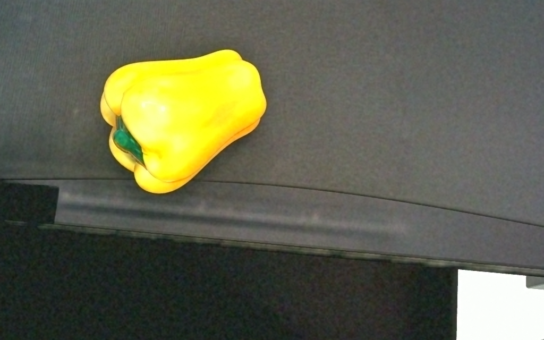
- the yellow toy pepper at (179,109) camera range: 10.3 in.
- measured depth of point (399,295): 41.8 in.
- point (440,65) range from camera: 12.9 in.
- point (521,181) camera distance: 12.4 in.
